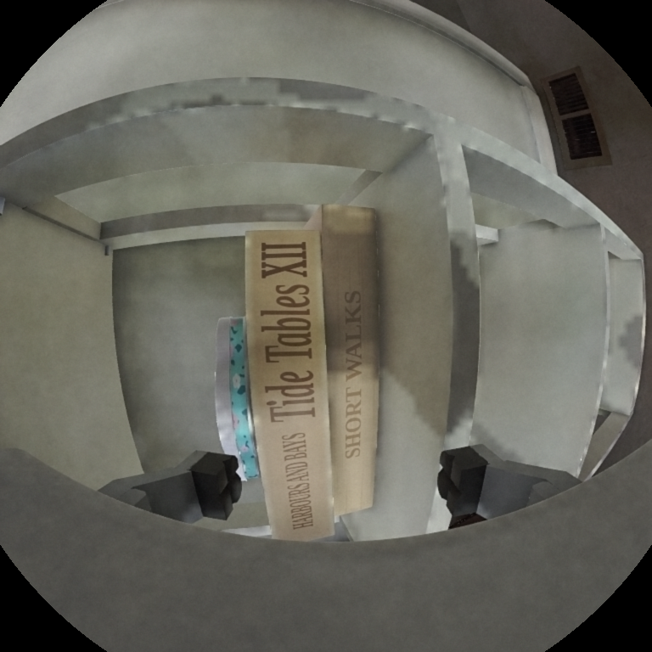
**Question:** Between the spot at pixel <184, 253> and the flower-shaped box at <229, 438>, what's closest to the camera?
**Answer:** the flower-shaped box at <229, 438>

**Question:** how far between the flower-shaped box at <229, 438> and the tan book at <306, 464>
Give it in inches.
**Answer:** 1.7 in

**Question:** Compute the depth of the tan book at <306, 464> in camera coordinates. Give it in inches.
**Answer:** 5.3 in

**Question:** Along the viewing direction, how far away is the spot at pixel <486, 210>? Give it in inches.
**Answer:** 14.0 in

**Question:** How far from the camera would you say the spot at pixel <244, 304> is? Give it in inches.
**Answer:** 10.8 in

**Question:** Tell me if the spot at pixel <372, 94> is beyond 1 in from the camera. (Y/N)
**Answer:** Y

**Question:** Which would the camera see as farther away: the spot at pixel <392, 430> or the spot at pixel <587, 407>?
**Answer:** the spot at pixel <587, 407>

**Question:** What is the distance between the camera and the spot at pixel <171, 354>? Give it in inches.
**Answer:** 10.1 in

